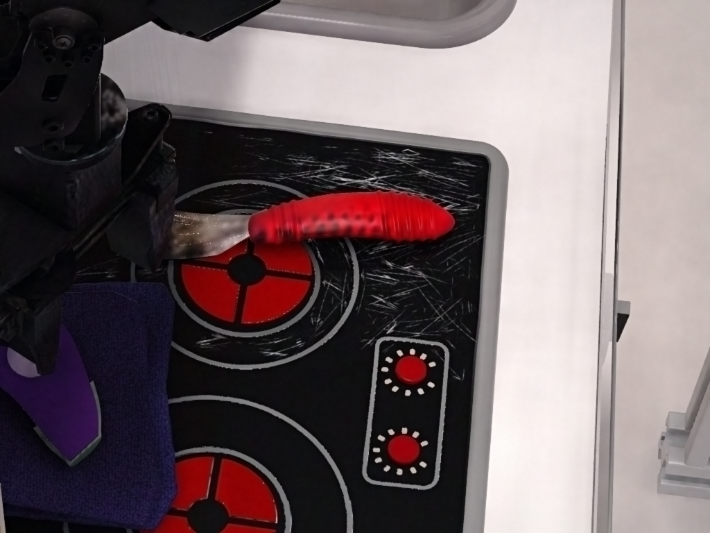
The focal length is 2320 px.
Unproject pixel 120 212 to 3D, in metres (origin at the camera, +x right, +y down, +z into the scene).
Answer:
(-0.084, -0.019, 0.831)

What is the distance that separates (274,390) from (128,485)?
7.3cm

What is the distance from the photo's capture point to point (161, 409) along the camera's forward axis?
887 mm

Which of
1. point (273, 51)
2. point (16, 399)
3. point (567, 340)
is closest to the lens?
point (16, 399)

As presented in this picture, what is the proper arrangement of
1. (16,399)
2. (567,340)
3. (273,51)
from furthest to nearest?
(273,51), (567,340), (16,399)

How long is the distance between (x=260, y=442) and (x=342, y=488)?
3.7 centimetres

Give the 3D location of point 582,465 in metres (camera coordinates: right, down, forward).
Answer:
(0.088, 0.077, 0.896)

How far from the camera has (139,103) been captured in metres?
0.97

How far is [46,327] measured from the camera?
2.637 ft

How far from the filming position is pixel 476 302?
0.93 m

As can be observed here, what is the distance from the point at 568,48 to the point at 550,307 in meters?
0.14

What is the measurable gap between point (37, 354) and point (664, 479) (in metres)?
0.76

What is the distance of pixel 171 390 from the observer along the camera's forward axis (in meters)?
0.90

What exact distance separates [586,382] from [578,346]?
0.02m

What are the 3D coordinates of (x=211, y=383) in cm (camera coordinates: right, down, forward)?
(-5.5, 4.5, 89.9)

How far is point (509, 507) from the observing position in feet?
2.90

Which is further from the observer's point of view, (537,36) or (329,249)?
(537,36)

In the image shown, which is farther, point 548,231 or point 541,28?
point 541,28

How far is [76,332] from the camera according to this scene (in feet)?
2.94

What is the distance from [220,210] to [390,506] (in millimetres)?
151

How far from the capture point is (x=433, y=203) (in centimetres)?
94.5

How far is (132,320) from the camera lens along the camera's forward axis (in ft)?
2.96
